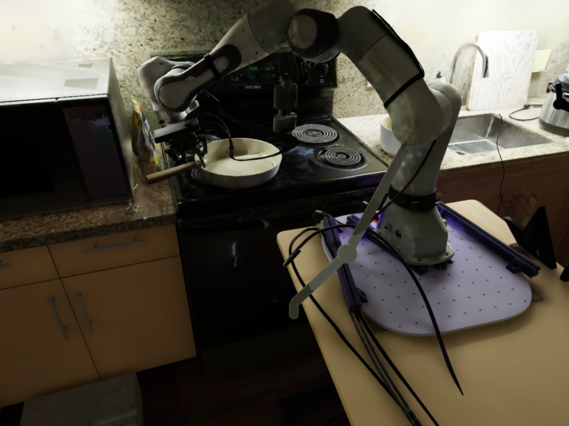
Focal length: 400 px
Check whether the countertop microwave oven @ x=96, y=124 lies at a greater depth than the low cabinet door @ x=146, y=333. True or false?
False
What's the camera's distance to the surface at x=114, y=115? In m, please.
1.2 metres
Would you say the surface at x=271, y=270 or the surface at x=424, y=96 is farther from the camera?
The surface at x=271, y=270
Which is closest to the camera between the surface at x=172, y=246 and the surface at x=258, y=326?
The surface at x=172, y=246
